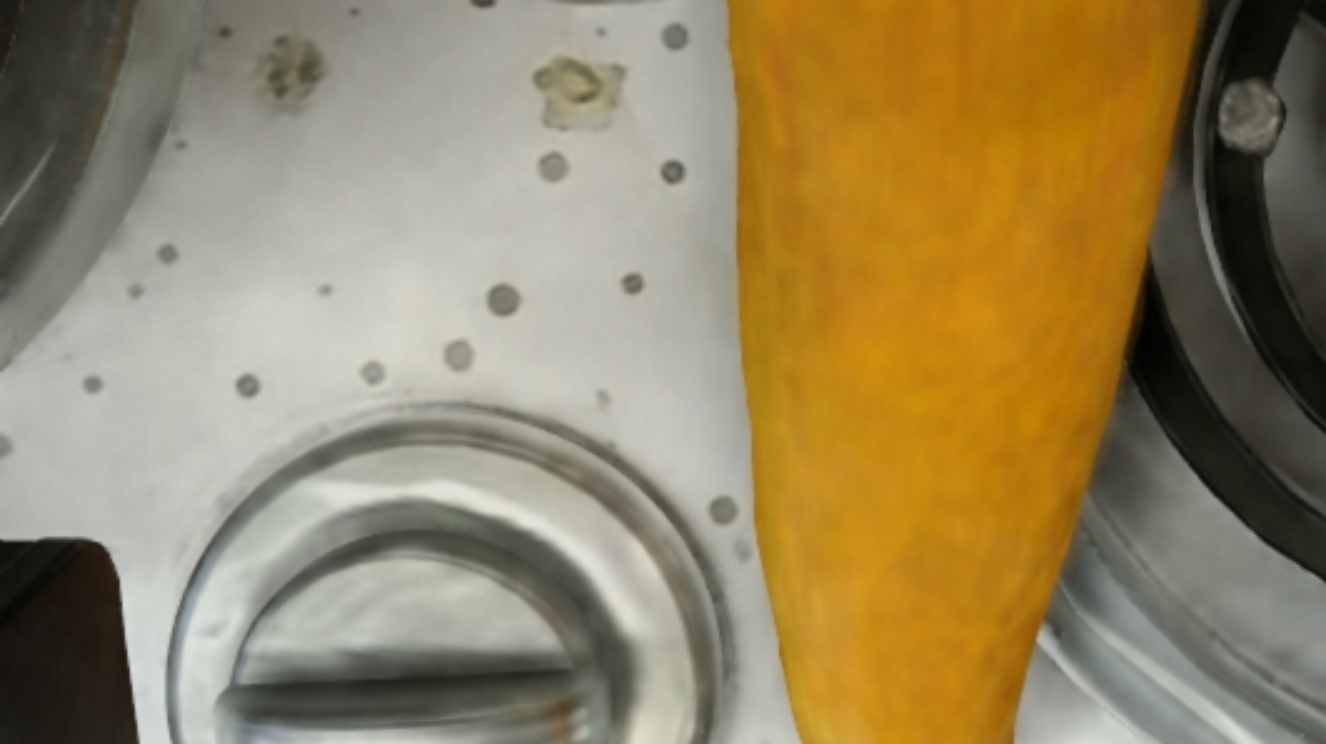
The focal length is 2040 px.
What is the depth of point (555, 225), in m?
0.199
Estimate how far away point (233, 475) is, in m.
0.202
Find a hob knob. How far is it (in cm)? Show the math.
Position in the image: (385, 675)
Opposite edges: (222, 691), (611, 691)
Apparent size = 611 - 222 = 389 px
Physical size ≈ 3.6 cm
Depth = focal length × physical size / apparent size = 2040 × 3.6 / 389 = 18.9 cm
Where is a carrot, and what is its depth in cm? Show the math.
Position in the image: (992, 215)
Opposite edges: (724, 254), (1156, 254)
Apparent size = 1156 - 724 = 432 px
Physical size ≈ 3.5 cm
Depth = focal length × physical size / apparent size = 2040 × 3.5 / 432 = 16.5 cm
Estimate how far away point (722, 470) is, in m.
0.202
